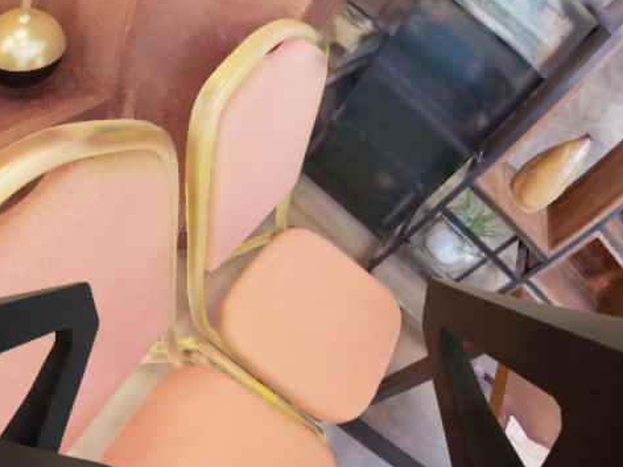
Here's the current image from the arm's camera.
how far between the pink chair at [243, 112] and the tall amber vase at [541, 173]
40.7 inches
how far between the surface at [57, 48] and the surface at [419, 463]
60.9 inches
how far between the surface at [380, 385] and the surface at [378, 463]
15.4 inches
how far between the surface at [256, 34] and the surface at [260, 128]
5.7 inches
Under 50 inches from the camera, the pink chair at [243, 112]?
yep
